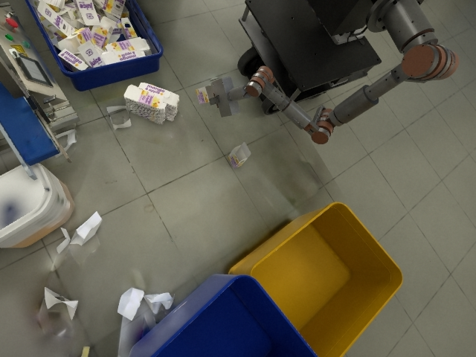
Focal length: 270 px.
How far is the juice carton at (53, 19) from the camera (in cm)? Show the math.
Actual size ≈ 7.5 cm
Edges: (46, 28), (58, 14)
Size in the image = √((58 − 46)² + (28 − 14)²) = 18 px
Distance from the camera = focal length × actual size ÷ size in the image = 270 × 7.5 ÷ 18 = 112.5 cm
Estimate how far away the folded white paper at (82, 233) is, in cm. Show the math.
Actual size ≈ 14.5 cm
Edges: (72, 243), (101, 217)
Size in the image = √((101 − 72)² + (243 − 217)²) = 39 px
Distance from the camera = focal length × actual size ÷ size in the image = 270 × 14.5 ÷ 39 = 100.4 cm
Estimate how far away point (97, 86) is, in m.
1.190
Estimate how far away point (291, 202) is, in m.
1.315
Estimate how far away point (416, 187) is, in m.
1.595
